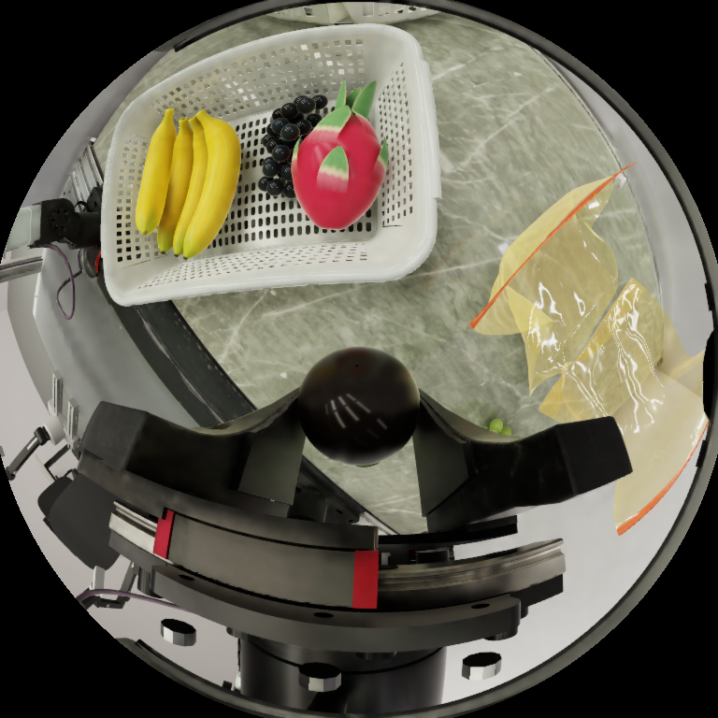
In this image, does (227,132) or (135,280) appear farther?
(135,280)

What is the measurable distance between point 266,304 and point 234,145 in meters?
0.196

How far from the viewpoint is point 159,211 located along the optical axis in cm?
18.8

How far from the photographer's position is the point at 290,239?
25.9 cm

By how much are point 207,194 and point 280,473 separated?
27.0cm

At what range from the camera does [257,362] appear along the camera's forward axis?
0.323 meters

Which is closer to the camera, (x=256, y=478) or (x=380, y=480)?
(x=256, y=478)

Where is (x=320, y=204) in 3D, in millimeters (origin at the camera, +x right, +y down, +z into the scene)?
(-32, -129, 185)

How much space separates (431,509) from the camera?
9.2 cm

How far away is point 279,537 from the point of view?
0.024 metres

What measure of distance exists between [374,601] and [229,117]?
41.0 cm

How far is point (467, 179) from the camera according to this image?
0.226 meters

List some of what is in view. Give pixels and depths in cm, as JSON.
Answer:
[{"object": "zip top bag", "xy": [561, 262], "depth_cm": 24.6}, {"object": "red dragon fruit", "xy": [342, 180], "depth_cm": 16.7}, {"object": "mangosteen", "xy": [350, 417], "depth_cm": 9.9}, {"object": "white plastic basket", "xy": [419, 231], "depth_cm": 16.3}, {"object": "single banana", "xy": [158, 163], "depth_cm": 16.8}]

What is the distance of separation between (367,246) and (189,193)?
0.725 feet

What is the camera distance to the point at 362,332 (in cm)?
30.1

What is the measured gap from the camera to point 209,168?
0.602 ft

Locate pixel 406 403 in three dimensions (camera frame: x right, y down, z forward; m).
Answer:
(0.020, 0.019, 0.107)
